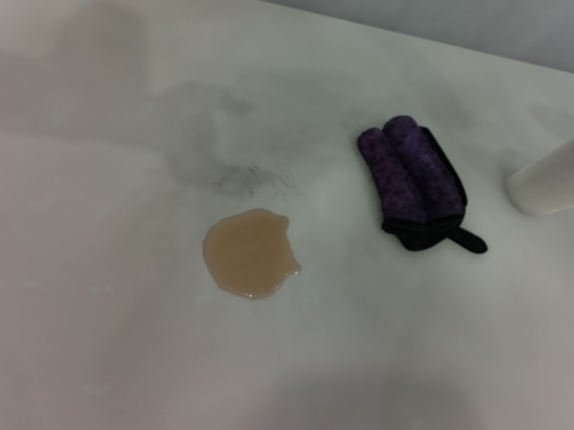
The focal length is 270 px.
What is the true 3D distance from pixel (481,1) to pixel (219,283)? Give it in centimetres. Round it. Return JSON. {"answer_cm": 49}
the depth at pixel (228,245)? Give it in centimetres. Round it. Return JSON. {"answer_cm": 21}
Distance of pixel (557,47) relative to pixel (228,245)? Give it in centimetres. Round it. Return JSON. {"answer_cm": 61}
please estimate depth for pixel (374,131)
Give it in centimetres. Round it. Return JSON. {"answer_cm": 25}
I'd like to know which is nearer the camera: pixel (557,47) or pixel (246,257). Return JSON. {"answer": "pixel (246,257)"}
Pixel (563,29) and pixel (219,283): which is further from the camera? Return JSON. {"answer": "pixel (563,29)"}
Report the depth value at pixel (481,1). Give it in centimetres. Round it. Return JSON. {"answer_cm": 35}
